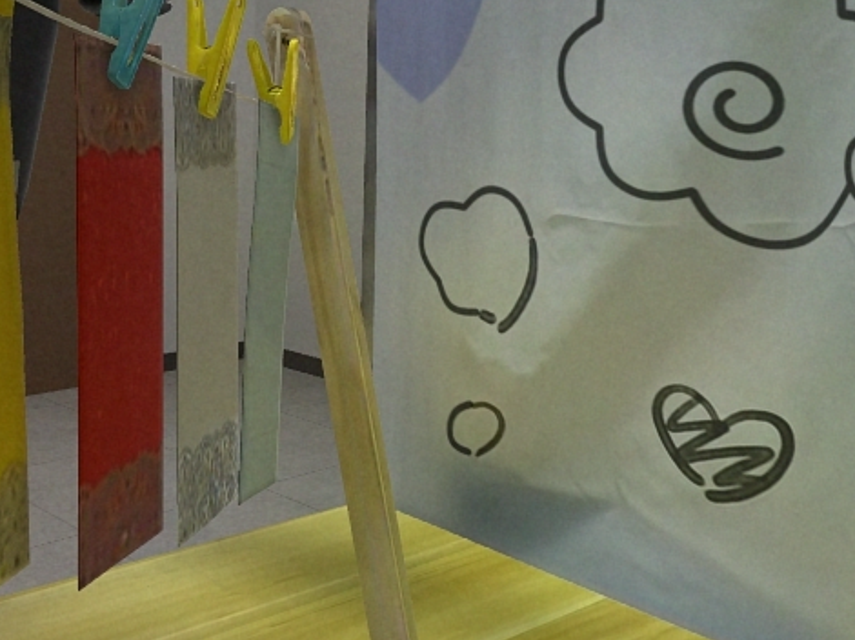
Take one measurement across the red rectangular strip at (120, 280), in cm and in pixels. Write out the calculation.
Actual size ≈ 18.7 cm
Edges: (118, 89), (123, 559)
Size in the image = sqrt((123 - 118)^2 + (559 - 89)^2) = 470 px
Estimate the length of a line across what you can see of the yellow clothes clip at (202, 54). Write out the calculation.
Actual size ≈ 2.1 cm
Edges: (187, 54), (232, 54)
Size in the image = 232 - 187 = 45 px
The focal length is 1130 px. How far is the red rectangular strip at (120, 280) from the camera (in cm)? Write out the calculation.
Depth = focal length * actual size / size in the image = 1130 * 18.7 / 470 = 45.0 cm
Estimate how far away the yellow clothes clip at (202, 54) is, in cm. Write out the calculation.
Depth = focal length * actual size / size in the image = 1130 * 2.1 / 45 = 52.7 cm
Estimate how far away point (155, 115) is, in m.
0.465
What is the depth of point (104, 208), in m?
0.427
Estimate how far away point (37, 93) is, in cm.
81.9
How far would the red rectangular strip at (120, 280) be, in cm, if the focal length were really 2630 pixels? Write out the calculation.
Depth = focal length * actual size / size in the image = 2630 * 18.7 / 470 = 104.6 cm
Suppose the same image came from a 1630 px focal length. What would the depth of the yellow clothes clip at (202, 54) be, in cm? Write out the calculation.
Depth = focal length * actual size / size in the image = 1630 * 2.1 / 45 = 76.1 cm
